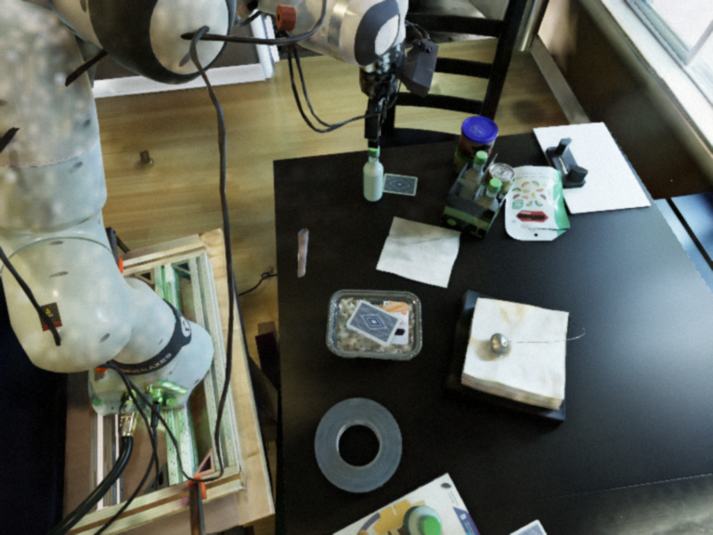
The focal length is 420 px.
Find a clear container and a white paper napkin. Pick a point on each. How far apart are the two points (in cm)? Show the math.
Clear container: pixel (399, 345), depth ≈ 80.7 cm
White paper napkin: pixel (415, 246), depth ≈ 99.1 cm
Difference in the image plane ≈ 20.7 cm
Depth difference = 99.1 - 80.7 = 18.4 cm
Straight-line distance = sqrt(difference in the image plane^2 + depth difference^2) = sqrt(20.7^2 + 18.4^2) = 27.7 cm
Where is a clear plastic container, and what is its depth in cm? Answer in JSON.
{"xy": [420, 344], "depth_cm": 80.1}
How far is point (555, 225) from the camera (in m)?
1.006
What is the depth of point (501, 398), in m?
0.783
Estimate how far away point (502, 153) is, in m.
1.139
